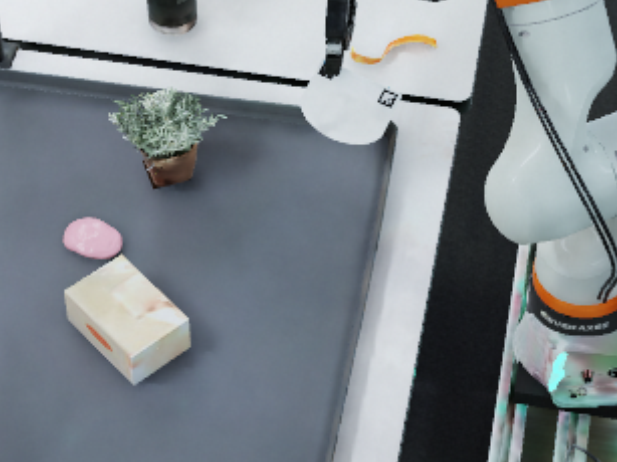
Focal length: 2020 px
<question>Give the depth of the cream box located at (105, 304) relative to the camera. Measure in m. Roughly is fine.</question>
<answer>In this image, the depth of the cream box located at (105, 304) is roughly 2.5 meters.</answer>
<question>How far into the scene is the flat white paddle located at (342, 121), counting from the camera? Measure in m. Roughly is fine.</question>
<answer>The flat white paddle located at (342, 121) is at a depth of 2.6 meters.</answer>
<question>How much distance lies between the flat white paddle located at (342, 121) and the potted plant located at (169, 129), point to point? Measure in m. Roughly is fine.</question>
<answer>The actual distance between the flat white paddle located at (342, 121) and the potted plant located at (169, 129) is close to 0.2 meters.</answer>
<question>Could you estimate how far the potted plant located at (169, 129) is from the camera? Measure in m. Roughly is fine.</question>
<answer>The range from the camera to the potted plant located at (169, 129) is 2.6 meters.</answer>
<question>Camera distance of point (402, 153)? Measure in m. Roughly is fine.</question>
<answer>Relative to the camera, point (402, 153) sits at a depth of 2.7 meters.</answer>
